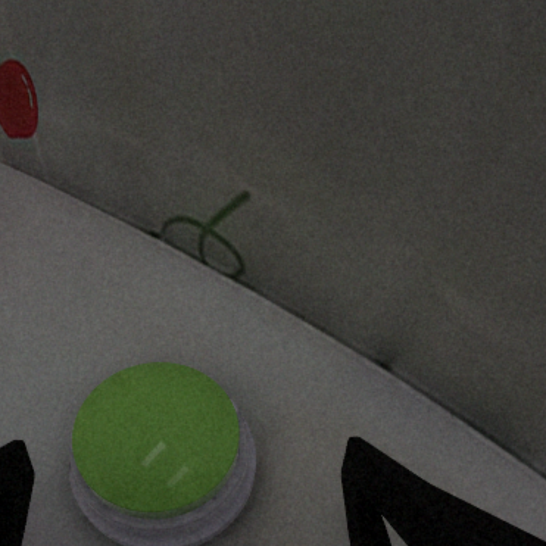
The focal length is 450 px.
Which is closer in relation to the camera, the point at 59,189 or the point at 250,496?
the point at 250,496

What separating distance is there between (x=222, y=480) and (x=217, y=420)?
24 mm

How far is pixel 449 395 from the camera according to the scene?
0.231 m

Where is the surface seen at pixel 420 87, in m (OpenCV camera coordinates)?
(0.057, -0.073, 0.159)

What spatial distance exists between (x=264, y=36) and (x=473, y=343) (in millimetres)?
171

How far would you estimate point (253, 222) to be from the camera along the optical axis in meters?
0.255

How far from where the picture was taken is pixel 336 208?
216 mm

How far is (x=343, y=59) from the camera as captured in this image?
0.171 metres

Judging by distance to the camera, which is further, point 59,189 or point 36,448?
point 59,189

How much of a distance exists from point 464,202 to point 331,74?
0.243 ft

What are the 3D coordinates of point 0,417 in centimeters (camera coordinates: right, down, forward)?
(-14.4, 7.1, 19.8)

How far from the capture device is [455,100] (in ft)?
0.503

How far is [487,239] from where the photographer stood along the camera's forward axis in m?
0.175

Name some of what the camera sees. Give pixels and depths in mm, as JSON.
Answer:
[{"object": "green button", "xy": [189, 476], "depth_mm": 151}]

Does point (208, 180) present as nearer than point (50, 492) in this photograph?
No

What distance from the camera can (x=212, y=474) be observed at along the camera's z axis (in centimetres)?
15.5

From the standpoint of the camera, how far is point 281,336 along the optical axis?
0.258 meters

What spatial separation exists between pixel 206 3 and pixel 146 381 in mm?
179
